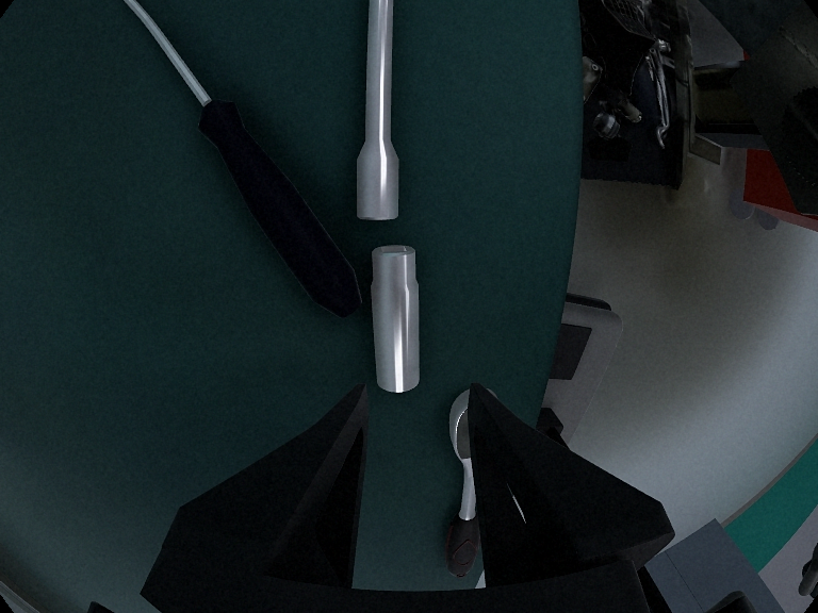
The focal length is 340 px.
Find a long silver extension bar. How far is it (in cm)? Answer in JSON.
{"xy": [376, 162], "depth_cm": 12.1}
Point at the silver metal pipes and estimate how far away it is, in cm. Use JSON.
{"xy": [660, 128], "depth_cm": 64.6}
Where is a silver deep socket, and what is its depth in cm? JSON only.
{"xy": [392, 357], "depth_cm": 14.8}
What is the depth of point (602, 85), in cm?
64.8
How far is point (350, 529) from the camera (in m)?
0.081
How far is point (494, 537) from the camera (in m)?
0.079
